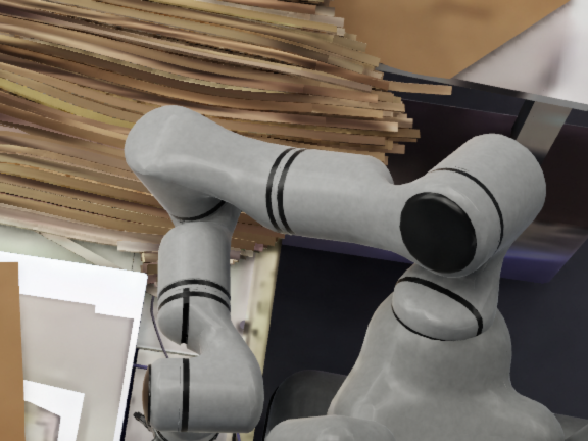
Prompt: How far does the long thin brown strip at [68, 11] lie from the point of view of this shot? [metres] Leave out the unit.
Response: 2.41

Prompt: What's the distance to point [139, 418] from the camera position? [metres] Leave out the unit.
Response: 2.26

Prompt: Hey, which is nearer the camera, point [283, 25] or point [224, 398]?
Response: point [224, 398]

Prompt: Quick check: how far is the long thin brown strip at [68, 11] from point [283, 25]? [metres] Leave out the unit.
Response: 0.20

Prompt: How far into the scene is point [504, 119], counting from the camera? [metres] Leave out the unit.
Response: 3.04

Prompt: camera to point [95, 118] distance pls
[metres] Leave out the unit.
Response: 2.40

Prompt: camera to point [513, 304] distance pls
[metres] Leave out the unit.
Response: 3.36

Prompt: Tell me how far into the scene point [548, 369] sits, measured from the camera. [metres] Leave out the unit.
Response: 3.35

